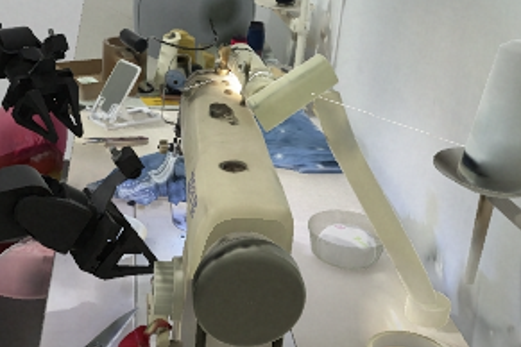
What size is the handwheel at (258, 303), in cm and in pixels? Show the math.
True size ≈ 10.0 cm
Edge pixels: (206, 251), (287, 332)
Apparent size = √((287 - 206)² + (332 - 251)²) = 115 px
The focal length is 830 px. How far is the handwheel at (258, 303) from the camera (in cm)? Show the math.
Distance from the camera = focal length · true size / apparent size = 830 · 10.0 / 115 = 72.2 cm
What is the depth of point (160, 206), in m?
1.225
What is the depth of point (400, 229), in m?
0.967
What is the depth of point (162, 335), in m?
0.800
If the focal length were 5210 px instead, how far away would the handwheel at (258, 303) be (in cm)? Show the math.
Distance from the camera = focal length · true size / apparent size = 5210 · 10.0 / 115 = 453.0 cm
